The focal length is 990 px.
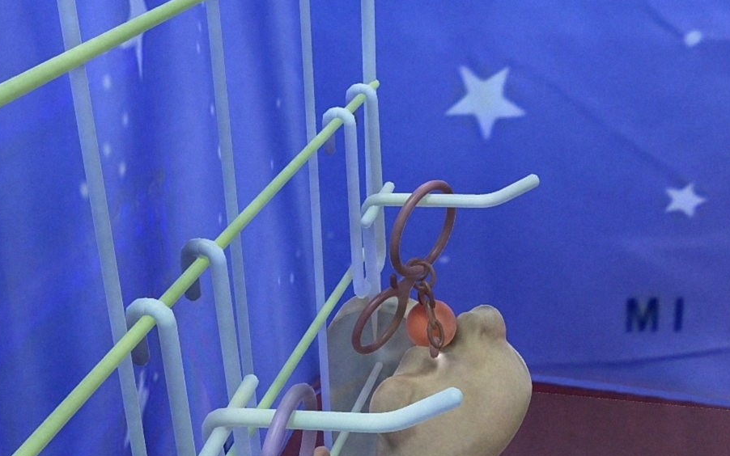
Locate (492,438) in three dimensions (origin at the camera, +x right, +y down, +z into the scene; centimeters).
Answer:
(3.8, 6.3, 29.3)

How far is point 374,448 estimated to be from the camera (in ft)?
1.152

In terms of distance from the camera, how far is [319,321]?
0.866 ft

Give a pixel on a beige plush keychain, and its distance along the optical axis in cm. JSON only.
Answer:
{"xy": [434, 448], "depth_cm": 28.9}

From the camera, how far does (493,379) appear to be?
0.975 feet

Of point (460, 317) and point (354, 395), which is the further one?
point (354, 395)

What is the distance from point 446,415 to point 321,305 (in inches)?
2.03

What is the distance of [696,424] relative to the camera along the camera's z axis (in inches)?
22.95

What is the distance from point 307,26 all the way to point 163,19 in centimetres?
8.1

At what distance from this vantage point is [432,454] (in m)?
0.289

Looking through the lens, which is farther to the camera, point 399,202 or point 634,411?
point 634,411

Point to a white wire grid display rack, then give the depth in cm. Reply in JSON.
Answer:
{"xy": [354, 436], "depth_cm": 35.1}

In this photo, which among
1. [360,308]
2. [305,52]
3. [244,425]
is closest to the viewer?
[244,425]

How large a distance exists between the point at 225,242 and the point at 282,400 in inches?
1.37

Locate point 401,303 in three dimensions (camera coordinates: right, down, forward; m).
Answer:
(0.011, 0.023, 0.293)

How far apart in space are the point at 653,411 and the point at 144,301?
0.486m

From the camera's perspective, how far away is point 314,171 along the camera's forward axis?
0.843 feet

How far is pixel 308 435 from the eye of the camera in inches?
7.96

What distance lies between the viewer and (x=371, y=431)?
0.592ft
